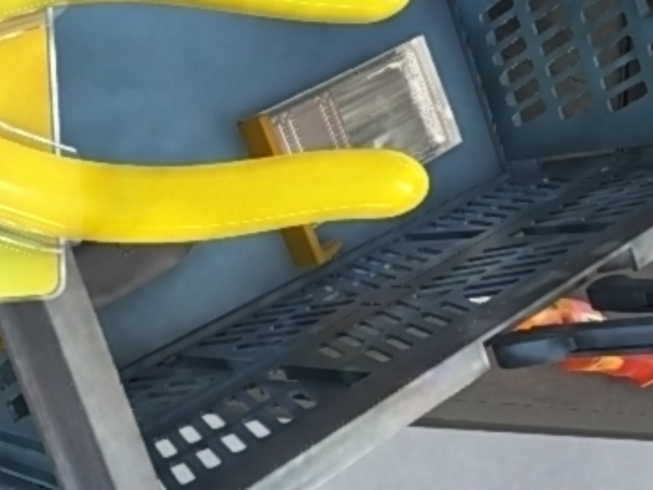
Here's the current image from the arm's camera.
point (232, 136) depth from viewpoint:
44.7 centimeters
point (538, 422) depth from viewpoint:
54.6 centimeters
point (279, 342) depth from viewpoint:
39.2 centimeters
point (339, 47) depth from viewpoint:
48.0 centimeters
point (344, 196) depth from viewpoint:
20.0 centimeters
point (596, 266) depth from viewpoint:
34.7 centimeters
